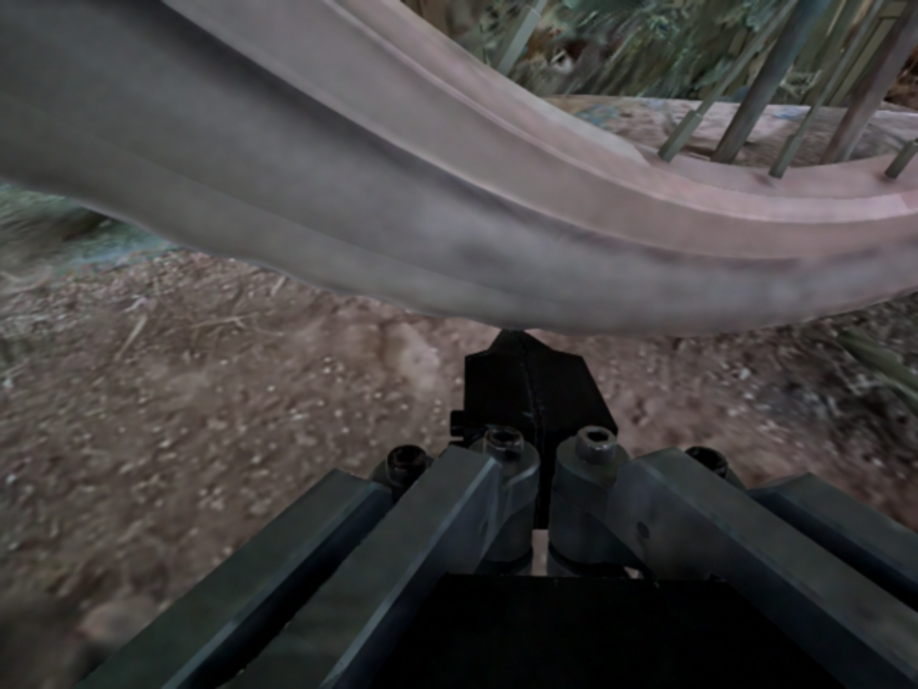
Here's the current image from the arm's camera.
1. How much should the claw move across and up or down to aim at point x=864, y=263?
10.7 cm right / 1.5 cm up
2. For the fingers to point straight at point x=839, y=137, how much horizontal and vertical travel is needed?
14.8 cm right / 4.9 cm up
3. distance left right from fingers to point x=812, y=260?
8.5 cm right
4. How far must the end effector move forward until its tips are level with point x=839, y=137?
about 10.6 cm
5. For this image, determine the depth of point x=864, y=263.
about 14.4 cm
6. would 2.6 cm of forward travel leave the gripper short of point x=812, y=260
(yes/no)
no
